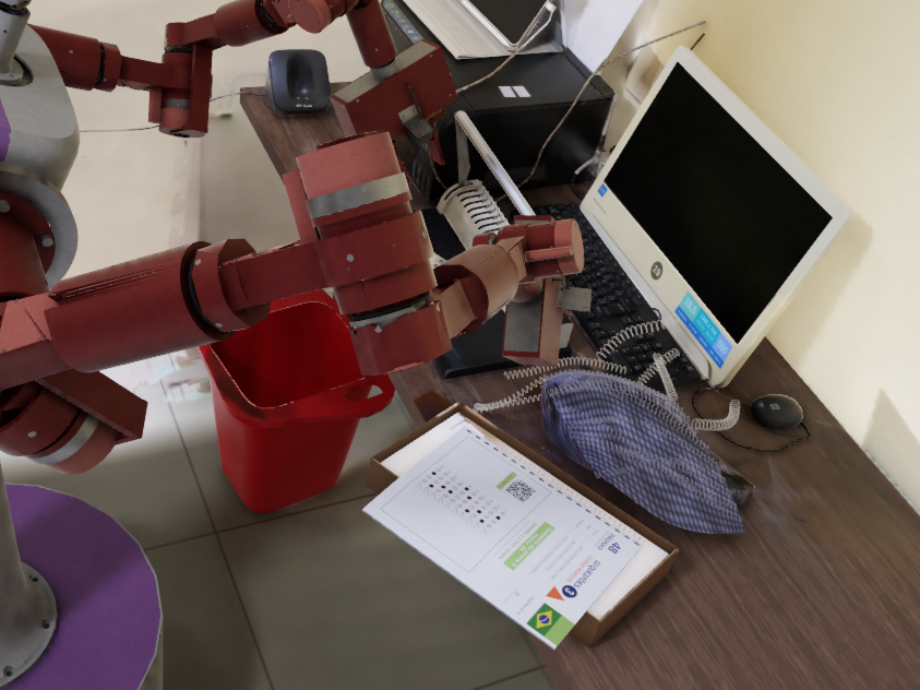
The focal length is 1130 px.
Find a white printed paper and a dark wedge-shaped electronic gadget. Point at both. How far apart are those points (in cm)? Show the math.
White printed paper: at (473, 540), depth ≈ 131.7 cm
Dark wedge-shaped electronic gadget: at (301, 78), depth ≈ 201.7 cm
Offset across the image ≈ 77.2 cm
Depth offset = 201.7 - 131.7 = 70.0 cm
Total distance = √(offset across the image² + depth offset²) = √(77.2² + 70.0²) = 104.2 cm
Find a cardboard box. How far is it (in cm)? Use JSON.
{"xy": [381, 476], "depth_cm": 138.7}
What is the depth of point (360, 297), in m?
0.75
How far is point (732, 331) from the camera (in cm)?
165.9
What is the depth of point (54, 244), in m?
1.10
